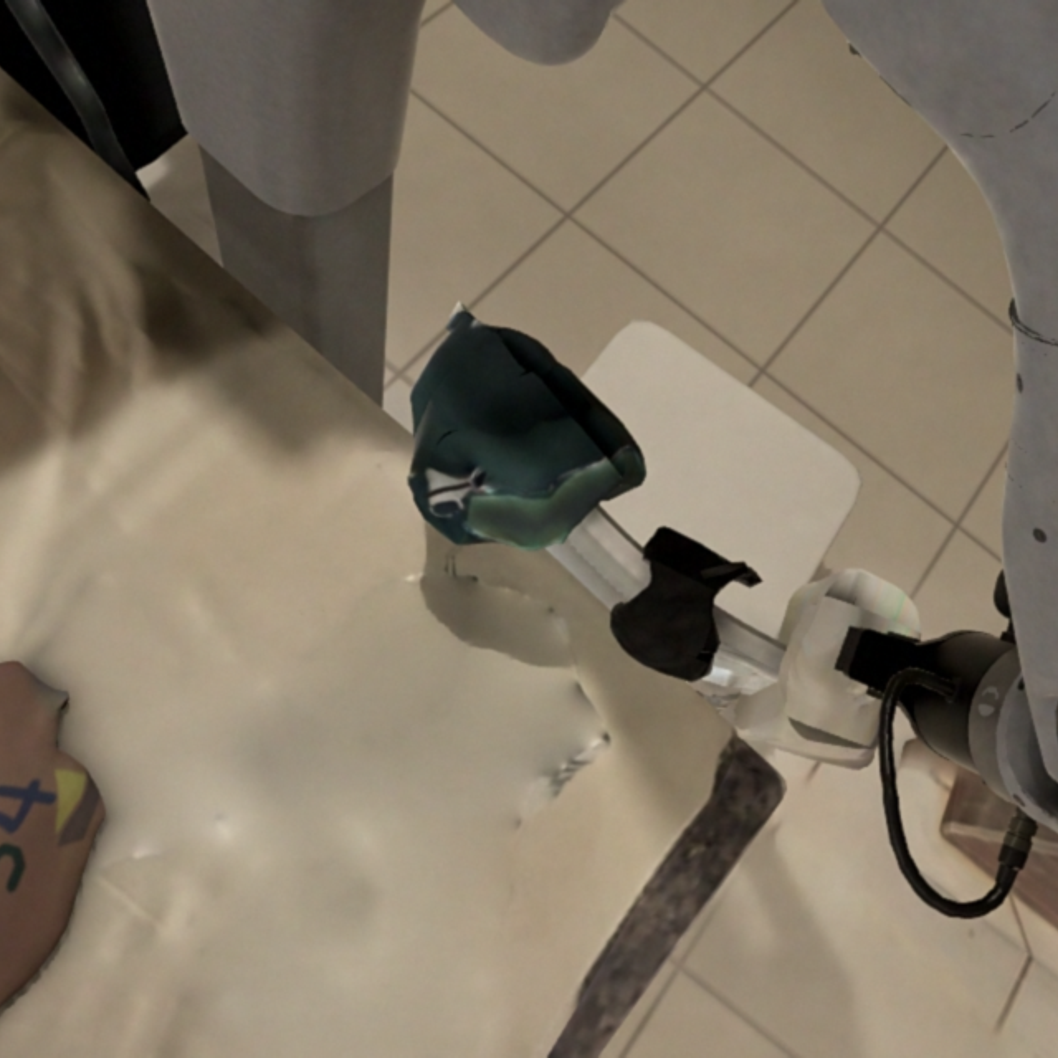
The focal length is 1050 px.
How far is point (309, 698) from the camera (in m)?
0.77
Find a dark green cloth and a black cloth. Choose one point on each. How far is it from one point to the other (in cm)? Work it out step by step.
Dark green cloth: at (506, 453), depth ≈ 66.8 cm
Black cloth: at (645, 627), depth ≈ 68.7 cm
Offset in the image plane ≈ 14.3 cm
Depth offset = 68.7 − 66.8 = 1.9 cm
Distance = √(offset in the image plane² + depth offset²) = √(14.3² + 1.9²) = 14.4 cm
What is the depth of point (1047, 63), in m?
0.23
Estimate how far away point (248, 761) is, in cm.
74.0
